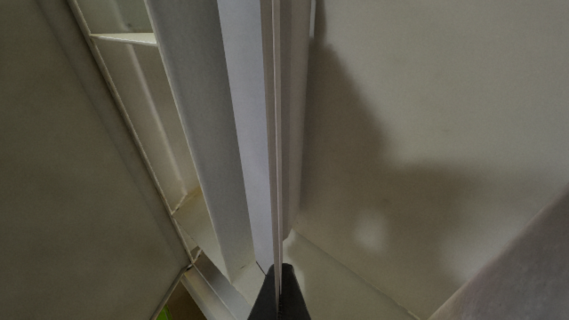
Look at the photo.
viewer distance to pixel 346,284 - 19.3 centimetres.
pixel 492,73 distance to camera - 8.5 centimetres.
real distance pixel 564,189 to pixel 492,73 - 5.8 centimetres.
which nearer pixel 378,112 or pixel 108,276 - Pixel 378,112.
